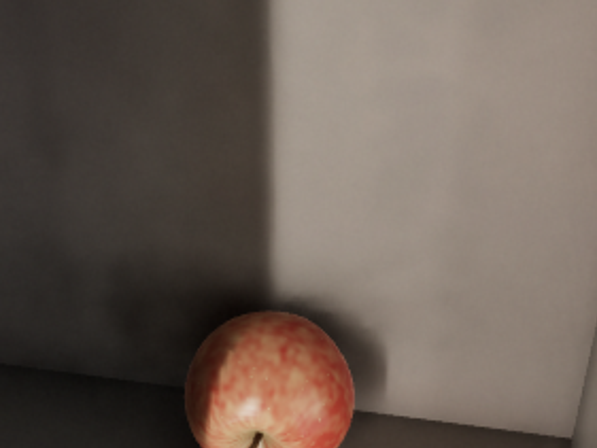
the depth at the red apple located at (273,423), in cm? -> 62.2 centimetres
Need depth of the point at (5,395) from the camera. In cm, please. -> 72.2 centimetres
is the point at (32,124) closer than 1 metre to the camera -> yes
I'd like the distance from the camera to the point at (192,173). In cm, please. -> 62.7 centimetres
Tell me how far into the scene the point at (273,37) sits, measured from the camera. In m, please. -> 0.571 metres
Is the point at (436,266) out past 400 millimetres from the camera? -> yes
